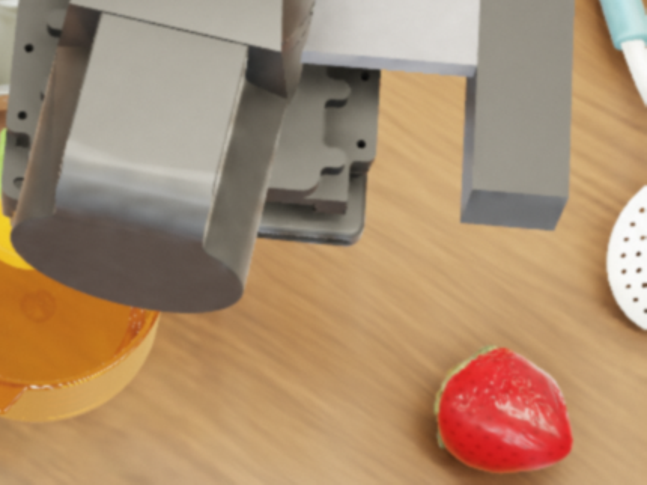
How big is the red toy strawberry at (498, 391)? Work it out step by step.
True size ≈ 4.1 cm
Opposite edges: (491, 345), (510, 472)
Size in the image = √((510 - 491)² + (472 - 345)²) = 128 px
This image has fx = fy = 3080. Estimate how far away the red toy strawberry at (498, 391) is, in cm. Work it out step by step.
Distance = focal length × true size / size in the image = 3080 × 4.1 / 128 = 98.7 cm
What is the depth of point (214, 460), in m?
1.003
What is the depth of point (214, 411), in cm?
100.9
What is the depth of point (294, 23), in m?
0.772
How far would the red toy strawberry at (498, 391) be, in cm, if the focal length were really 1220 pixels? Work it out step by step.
Distance = focal length × true size / size in the image = 1220 × 4.1 / 128 = 39.1 cm
